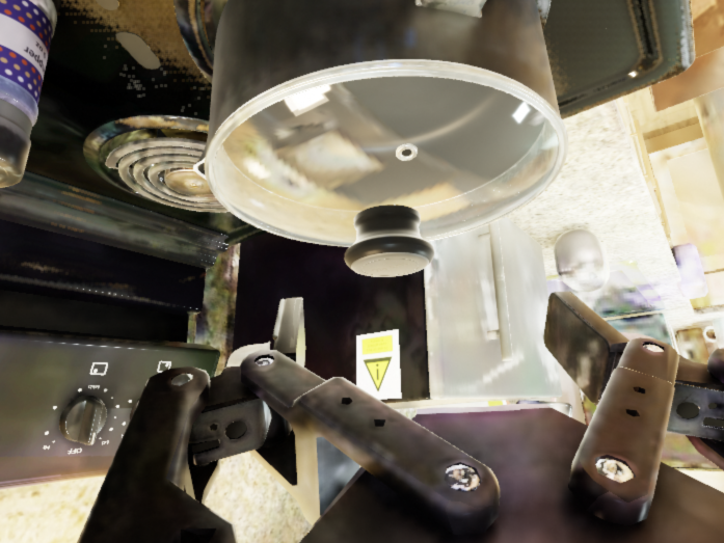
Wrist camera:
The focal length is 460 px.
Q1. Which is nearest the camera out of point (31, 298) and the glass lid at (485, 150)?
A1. The glass lid at (485, 150).

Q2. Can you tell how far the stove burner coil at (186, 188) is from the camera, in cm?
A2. Roughly 45.7cm.

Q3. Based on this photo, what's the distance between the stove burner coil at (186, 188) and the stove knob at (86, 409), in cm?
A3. Roughly 24.8cm.

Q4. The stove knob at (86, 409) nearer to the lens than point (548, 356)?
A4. Yes.

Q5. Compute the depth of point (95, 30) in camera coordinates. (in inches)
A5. Roughly 11.2in.

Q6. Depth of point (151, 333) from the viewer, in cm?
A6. Roughly 60.4cm.

